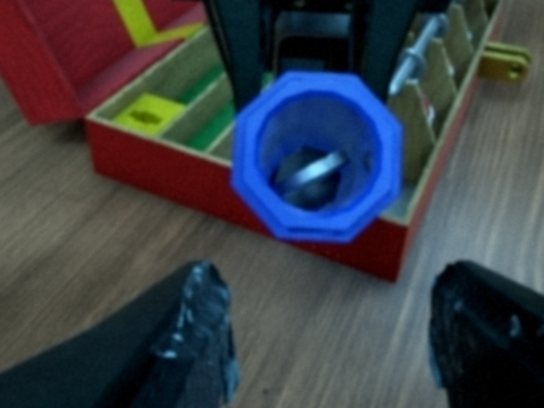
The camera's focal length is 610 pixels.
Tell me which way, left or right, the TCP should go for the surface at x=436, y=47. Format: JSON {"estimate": "right"}
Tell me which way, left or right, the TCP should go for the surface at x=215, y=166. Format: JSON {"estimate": "left"}
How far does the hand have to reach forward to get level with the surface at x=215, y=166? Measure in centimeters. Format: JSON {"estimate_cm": 19.7}
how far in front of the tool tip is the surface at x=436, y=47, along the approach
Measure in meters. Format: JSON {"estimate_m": 0.269}
